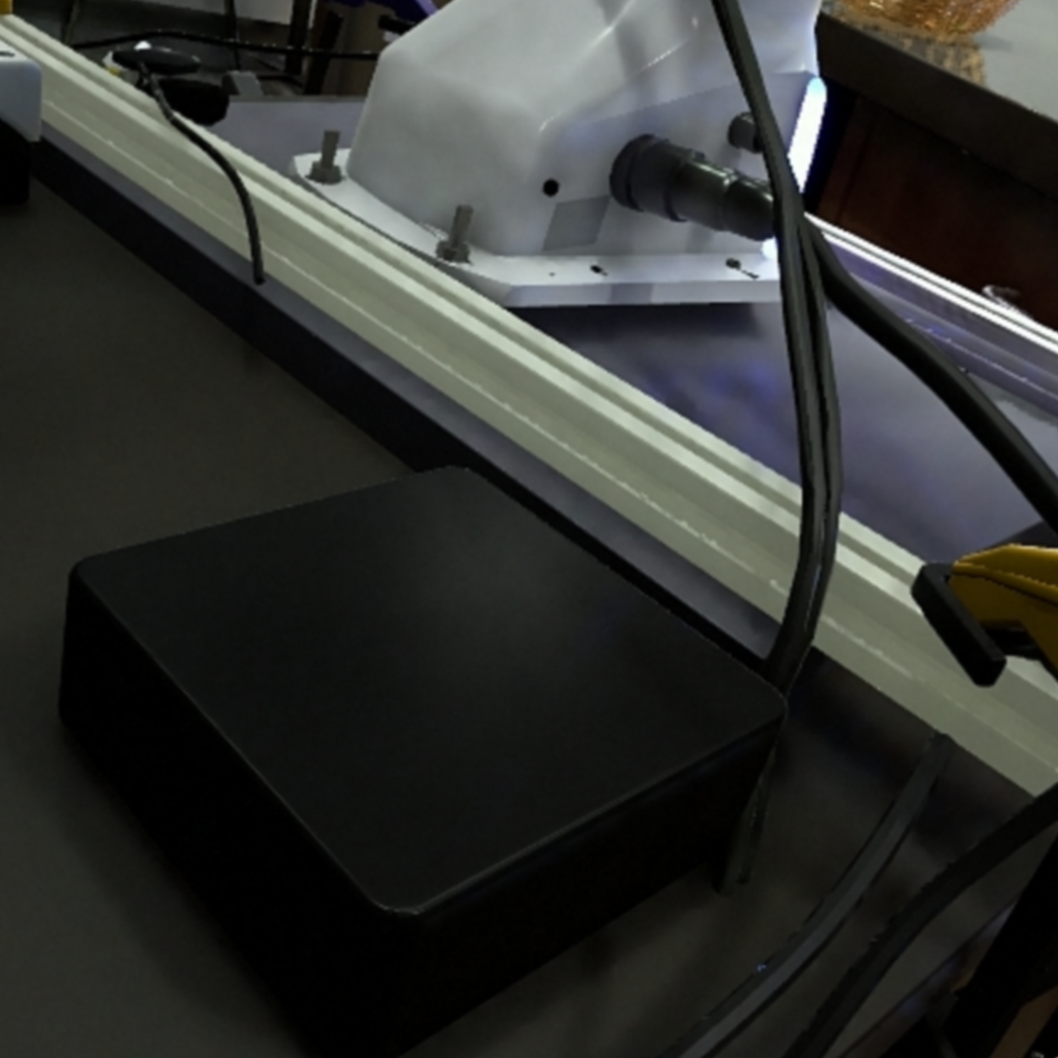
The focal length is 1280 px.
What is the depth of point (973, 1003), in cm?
28.9
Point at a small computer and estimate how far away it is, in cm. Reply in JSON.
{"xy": [452, 669], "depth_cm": 26.0}
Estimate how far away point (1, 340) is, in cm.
42.9
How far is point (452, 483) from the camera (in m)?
0.328
